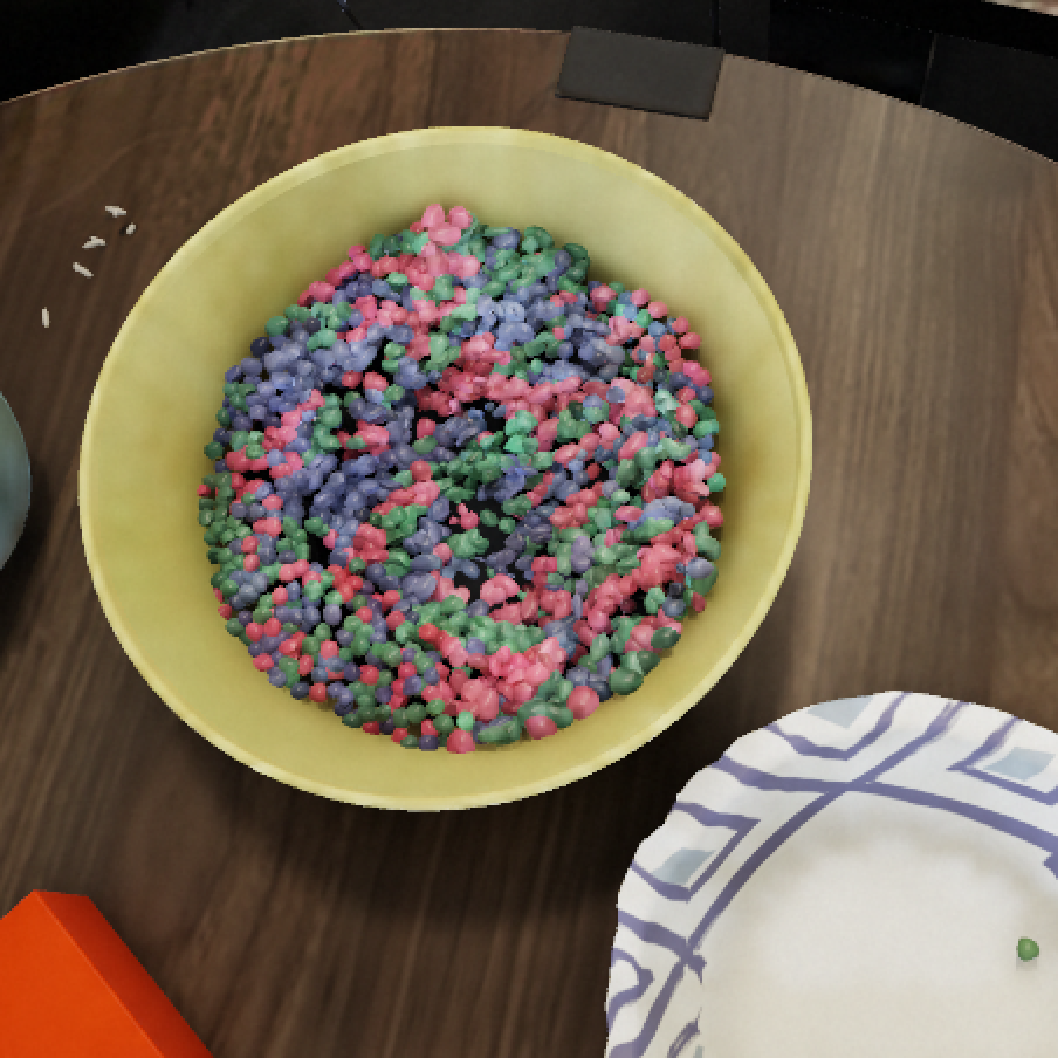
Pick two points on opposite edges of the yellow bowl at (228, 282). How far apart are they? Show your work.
Real size: about 17.8 cm
Edges: (80, 468), (811, 468)
Size in pixels = 811 - 80 = 731 px
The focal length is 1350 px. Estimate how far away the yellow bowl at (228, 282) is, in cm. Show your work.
Distance from the camera = focal length * real size / size in pixels = 1350 * 17.8 / 731 = 32.9 cm
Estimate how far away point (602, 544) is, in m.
0.360
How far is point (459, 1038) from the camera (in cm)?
34.2
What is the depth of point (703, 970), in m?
0.338
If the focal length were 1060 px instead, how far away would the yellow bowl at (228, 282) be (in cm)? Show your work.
Distance from the camera = focal length * real size / size in pixels = 1060 * 17.8 / 731 = 25.8 cm
